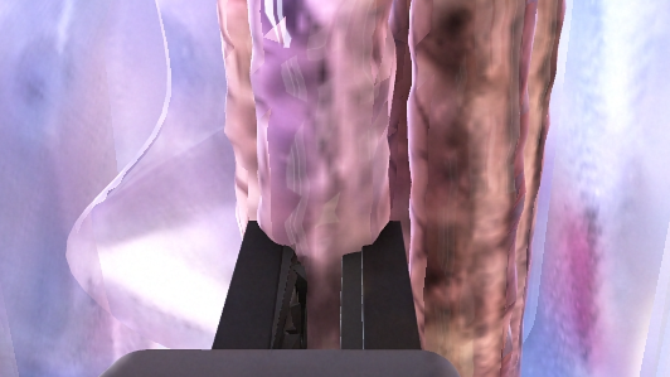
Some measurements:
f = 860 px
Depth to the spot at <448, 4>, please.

The spot at <448, 4> sits about 13.7cm away.

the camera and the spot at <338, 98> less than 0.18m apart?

yes

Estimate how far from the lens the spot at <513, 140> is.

Roughly 14.6cm.

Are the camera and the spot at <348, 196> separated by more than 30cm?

no

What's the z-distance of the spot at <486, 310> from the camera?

Somewhere near 15.8cm.

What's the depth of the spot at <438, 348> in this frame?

The depth is 16.2cm.

